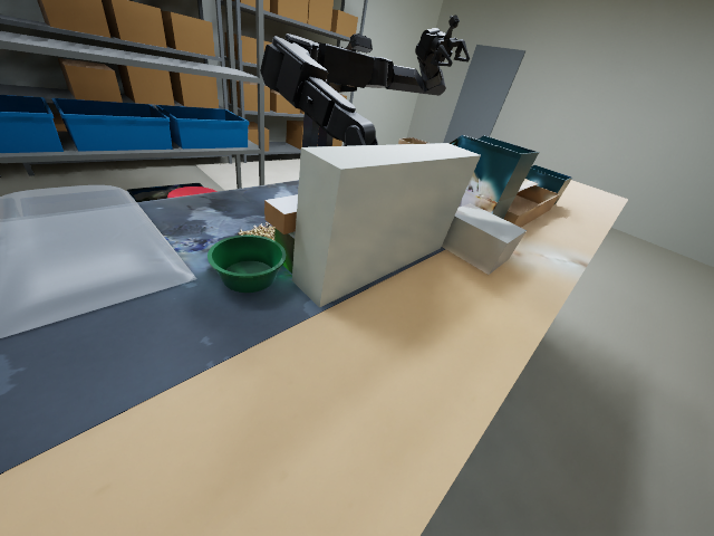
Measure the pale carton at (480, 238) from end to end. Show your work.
Actual size ≈ 16.3 cm
Endpoints: (450, 224), (511, 254)
Size in pixels = √((511 - 450)² + (254 - 224)²) = 68 px
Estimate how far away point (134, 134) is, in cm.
170.3
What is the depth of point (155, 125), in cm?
174.8
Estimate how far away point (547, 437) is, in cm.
142.5
